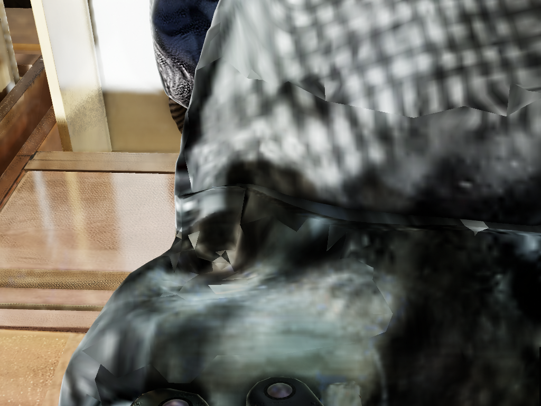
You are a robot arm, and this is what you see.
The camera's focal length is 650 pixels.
Q1. does the camera sit more than 35 cm from pixel (134, 49)
True or false?
A1. true

Q2. how far away is pixel (232, 197) from the camera in this shot
Measure in centimeters. Number only.
A2. 16.0

Q3. Give me the depth of pixel (317, 359). Measure in centimeters. Number only.
A3. 12.5

Q4. Tell me the distance from the viewpoint to pixel (19, 333). Measure in centimeters. Number only.
A4. 39.2

Q5. How far off is pixel (196, 112) from whoever took this picture, in centimeters? Number only.
A5. 14.6

Q6. What distance is pixel (327, 191) from the camera at, in centimeters? Number only.
A6. 15.1

Q7. How far off is pixel (327, 191) from pixel (220, 161), in centimeters? Number only.
A7. 2.7

